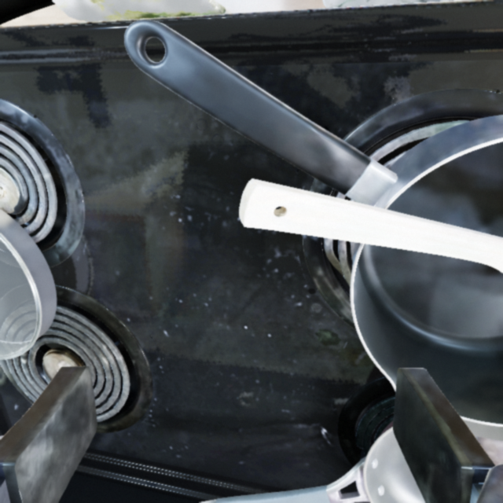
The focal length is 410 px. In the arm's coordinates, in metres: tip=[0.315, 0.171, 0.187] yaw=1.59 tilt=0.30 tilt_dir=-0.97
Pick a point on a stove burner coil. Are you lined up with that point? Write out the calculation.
Stove burner coil: pixel (10, 178)
Going straight down, the gripper lands at: (321, 180)
Error right in the image ≈ -0.321 m
Error up in the image ≈ -0.018 m
Image right, in the arm's axes = (cos(yaw), sin(yaw)) = (cos(1.59), sin(1.59)) = (-0.019, 1.000)
Image up, in the arm's axes = (-sin(yaw), cos(yaw)) = (-1.000, -0.019)
Move = error right · image right + error up · image up = -0.321 · (-0.019, 1.000) + (-0.018) · (-1.000, -0.019) = (0.024, -0.321) m
New position = tip + move = (0.315, 0.171) + (0.024, -0.321) = (0.339, -0.150) m
Length of the move = √(0.024² + (-0.321)²) = 0.322 m
Lined up (within 0.02 m)? 0.322 ≥ 0.02, so no
